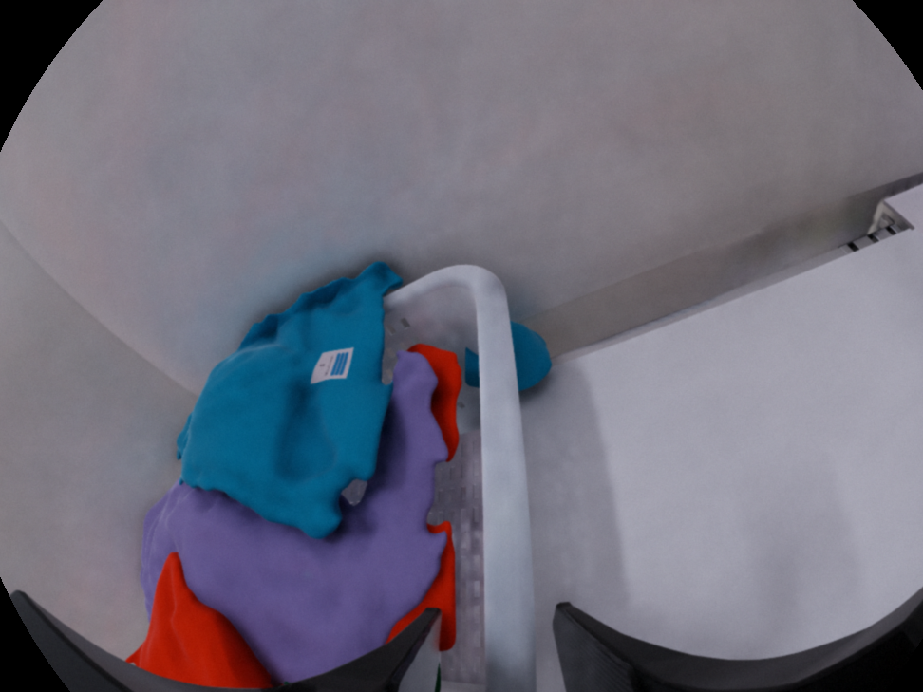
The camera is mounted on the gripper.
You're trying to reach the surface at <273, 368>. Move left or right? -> left
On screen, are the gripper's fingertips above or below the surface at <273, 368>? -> below
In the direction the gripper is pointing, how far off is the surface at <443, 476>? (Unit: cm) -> 13.2
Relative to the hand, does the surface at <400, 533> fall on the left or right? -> left
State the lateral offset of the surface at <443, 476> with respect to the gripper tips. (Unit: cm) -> 3.0 left
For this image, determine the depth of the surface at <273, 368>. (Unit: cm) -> 16.6
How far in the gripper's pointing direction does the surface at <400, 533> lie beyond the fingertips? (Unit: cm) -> 2.3
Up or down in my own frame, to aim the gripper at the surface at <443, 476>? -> down
